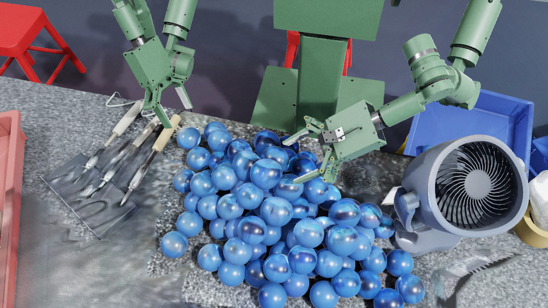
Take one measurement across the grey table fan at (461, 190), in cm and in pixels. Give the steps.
True size: about 31.6 cm
Opposite edges: (391, 213), (528, 169)
Apparent size = sqrt((528 - 391)^2 + (213 - 169)^2) = 144 px
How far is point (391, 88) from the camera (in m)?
2.318
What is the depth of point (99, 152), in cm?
115.5
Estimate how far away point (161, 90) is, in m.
1.076
